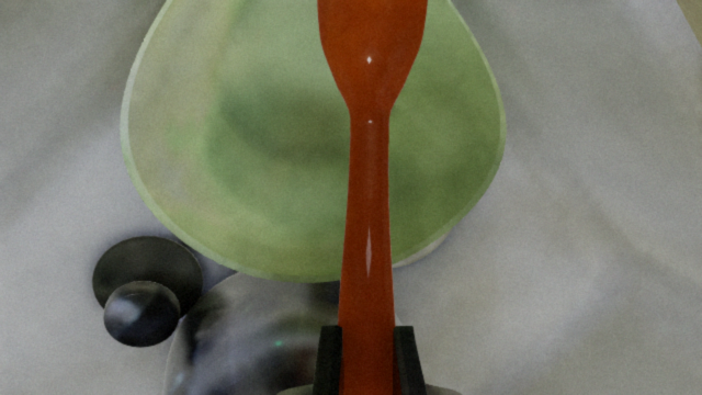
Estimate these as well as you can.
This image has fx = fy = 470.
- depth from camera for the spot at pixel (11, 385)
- ~34.8 cm.
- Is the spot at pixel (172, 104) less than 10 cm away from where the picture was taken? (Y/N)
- N.
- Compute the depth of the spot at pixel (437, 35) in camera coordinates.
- ~26.9 cm.
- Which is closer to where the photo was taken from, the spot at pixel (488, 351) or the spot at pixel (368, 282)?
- The spot at pixel (368, 282).
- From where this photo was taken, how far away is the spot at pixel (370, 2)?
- ~13.8 cm.
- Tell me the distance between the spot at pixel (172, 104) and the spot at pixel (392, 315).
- ~18.3 cm.
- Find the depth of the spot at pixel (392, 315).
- ~15.2 cm.
